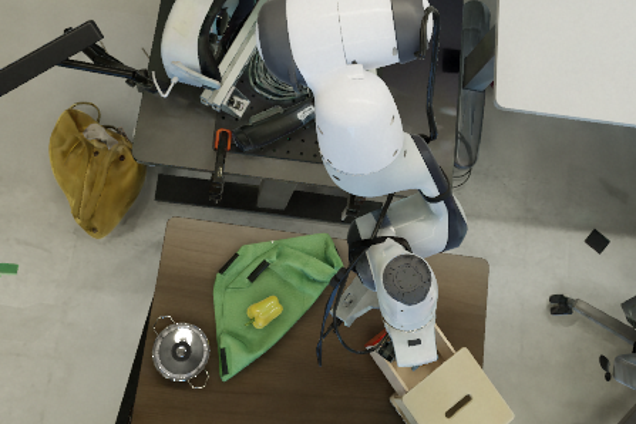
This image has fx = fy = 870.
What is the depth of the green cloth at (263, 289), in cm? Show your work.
Actual size ≈ 27.0 cm
Edge pixels: (216, 337), (320, 233)
Size in the image = √((320 − 216)² + (337 − 233)²) = 147 px
Distance = focal length × actual size / size in the image = 870 × 27.0 / 147 = 159.8 cm
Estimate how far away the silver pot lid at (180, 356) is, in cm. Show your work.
Actual size ≈ 9.6 cm
Edge pixels: (180, 323), (180, 379)
Size in the image = 379 − 323 = 56 px
Distance = focal length × actual size / size in the image = 870 × 9.6 / 56 = 149.1 cm
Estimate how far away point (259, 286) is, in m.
1.63
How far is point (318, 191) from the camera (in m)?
2.42
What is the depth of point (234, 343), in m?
1.58
